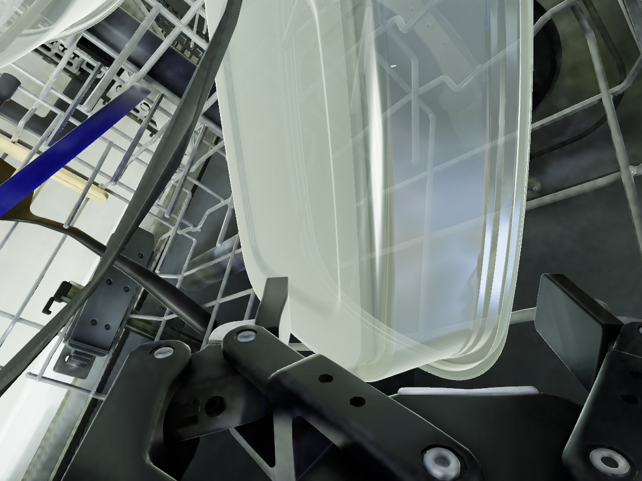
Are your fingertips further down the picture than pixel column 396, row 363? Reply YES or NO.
NO.
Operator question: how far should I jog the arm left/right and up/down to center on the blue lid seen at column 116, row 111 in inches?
Left by 5 inches, then up by 2 inches.
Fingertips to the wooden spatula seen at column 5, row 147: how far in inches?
16 inches.
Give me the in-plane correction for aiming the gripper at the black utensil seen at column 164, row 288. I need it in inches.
Left by 7 inches, then down by 4 inches.
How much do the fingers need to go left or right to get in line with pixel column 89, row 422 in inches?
Left by 11 inches.
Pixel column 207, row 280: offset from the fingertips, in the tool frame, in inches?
Left by 7 inches, then down by 5 inches, then forward by 13 inches.
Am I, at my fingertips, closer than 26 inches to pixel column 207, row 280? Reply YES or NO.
YES.
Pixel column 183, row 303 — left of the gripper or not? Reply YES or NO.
YES.
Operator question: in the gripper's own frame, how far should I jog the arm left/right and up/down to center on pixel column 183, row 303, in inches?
Left by 6 inches, then down by 5 inches.
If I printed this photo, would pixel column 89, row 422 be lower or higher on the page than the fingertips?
Lower.
